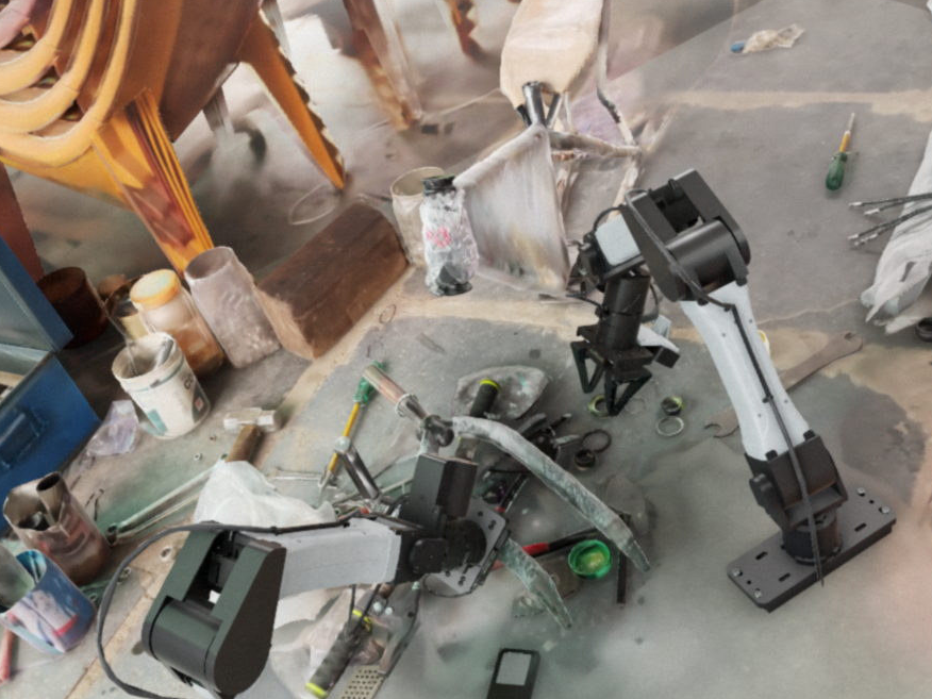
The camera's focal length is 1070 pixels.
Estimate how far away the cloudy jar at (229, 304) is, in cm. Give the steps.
Physical size ≈ 20.9 cm
Edge pixels: (203, 251), (258, 361)
Size in pixels = √((258 - 203)² + (361 - 251)²) = 123 px
Distance = focal length × physical size / size in pixels = 1070 × 20.9 / 123 = 181.8 cm
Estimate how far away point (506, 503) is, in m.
1.444
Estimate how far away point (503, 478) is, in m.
1.475
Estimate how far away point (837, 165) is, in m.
1.765
